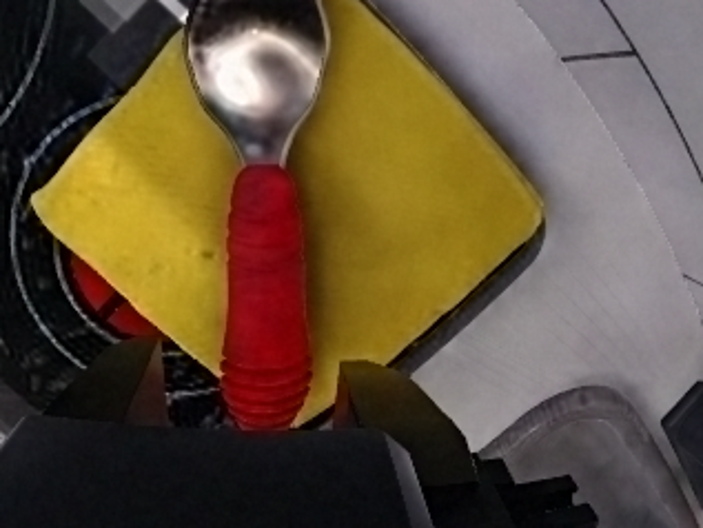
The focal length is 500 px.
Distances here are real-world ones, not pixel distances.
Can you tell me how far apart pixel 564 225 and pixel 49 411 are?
147 millimetres

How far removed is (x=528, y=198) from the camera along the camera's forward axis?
0.432 feet

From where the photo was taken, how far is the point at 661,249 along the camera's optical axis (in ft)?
0.524

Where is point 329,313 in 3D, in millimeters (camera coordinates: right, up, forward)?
(-6, -13, 134)

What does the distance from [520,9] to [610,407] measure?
5.65 inches

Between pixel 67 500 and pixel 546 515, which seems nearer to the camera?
pixel 67 500

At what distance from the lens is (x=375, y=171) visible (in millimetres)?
124

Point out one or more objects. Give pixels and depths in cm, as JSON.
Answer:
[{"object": "red handled spoon", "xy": [265, 3], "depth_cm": 10.3}]

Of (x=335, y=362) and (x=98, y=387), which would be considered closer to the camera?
(x=98, y=387)

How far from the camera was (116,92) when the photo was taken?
0.113 m

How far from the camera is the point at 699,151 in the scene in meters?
0.105

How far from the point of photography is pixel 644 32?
90 millimetres

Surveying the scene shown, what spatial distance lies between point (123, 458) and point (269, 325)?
0.090 m

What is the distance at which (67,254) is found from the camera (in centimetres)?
12.4

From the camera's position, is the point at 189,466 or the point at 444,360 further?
the point at 444,360

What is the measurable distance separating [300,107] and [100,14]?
2.35 inches

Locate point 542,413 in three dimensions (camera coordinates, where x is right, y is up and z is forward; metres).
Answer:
(0.070, -0.054, 0.167)

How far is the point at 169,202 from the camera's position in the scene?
0.386 feet
